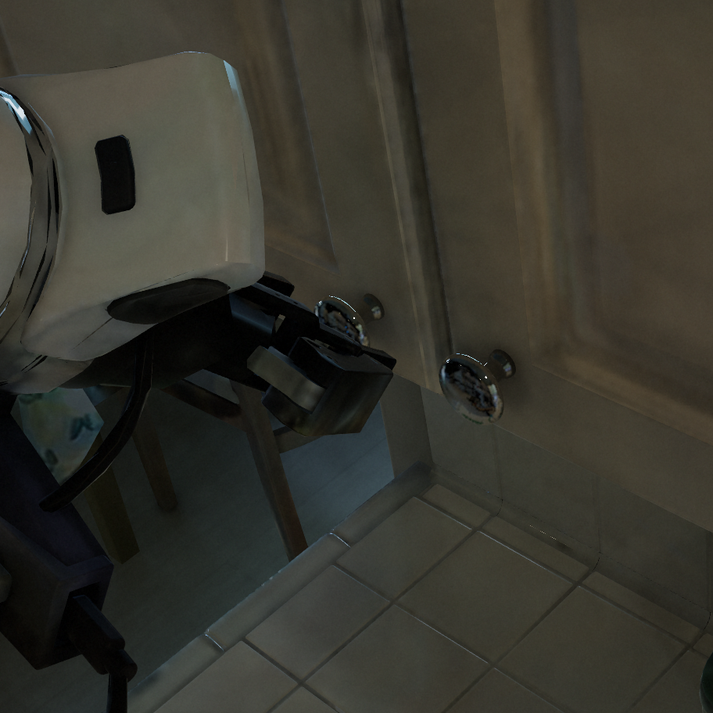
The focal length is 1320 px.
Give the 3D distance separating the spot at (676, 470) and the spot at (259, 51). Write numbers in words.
two hundred forty-one millimetres
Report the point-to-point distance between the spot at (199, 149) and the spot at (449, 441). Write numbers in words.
eight hundred ninety-two millimetres
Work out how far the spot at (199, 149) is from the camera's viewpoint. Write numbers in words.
three hundred fifty millimetres
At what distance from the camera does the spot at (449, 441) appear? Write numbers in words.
one thousand two hundred twenty-three millimetres
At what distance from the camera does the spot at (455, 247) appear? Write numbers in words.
five hundred twenty-six millimetres
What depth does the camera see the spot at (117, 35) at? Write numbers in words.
six hundred twenty-seven millimetres
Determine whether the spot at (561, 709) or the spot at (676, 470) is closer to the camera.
the spot at (676, 470)
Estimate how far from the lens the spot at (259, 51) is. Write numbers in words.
five hundred fifty-four millimetres
